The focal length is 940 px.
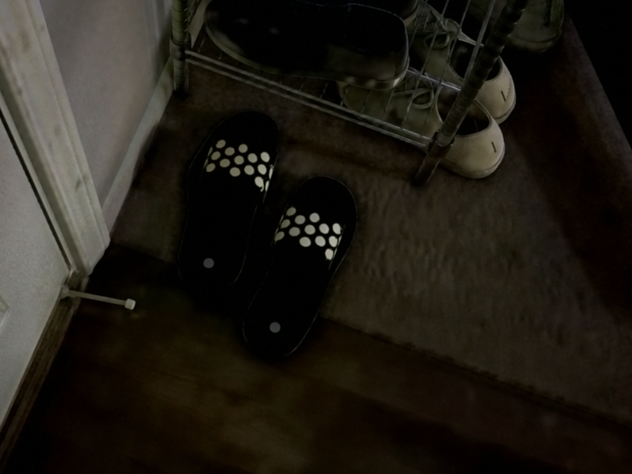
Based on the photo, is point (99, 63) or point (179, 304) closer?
point (99, 63)

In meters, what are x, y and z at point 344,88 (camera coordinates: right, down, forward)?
(0.044, -0.229, 1.448)

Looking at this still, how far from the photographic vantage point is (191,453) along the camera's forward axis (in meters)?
1.279

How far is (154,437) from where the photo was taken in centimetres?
128.1

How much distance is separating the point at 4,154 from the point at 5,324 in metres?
0.265

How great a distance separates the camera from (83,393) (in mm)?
1290

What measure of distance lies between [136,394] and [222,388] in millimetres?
119

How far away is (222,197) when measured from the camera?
1.380m

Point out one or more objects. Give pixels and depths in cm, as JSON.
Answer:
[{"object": "slide sandal", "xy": [326, 233], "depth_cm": 134.6}, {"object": "black shoe", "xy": [350, 49], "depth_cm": 125.9}]

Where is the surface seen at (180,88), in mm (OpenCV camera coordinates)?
(-206, -225, 1429)

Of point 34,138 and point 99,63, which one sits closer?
point 34,138

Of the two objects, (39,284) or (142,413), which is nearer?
(39,284)

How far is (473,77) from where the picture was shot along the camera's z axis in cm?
113.1

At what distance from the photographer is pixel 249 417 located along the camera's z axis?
4.277 feet

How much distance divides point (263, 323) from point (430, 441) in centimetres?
28.8

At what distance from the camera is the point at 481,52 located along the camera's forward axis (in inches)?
42.86

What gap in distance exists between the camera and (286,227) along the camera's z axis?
1.346 metres

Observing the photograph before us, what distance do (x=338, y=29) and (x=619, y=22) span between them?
46.5 centimetres
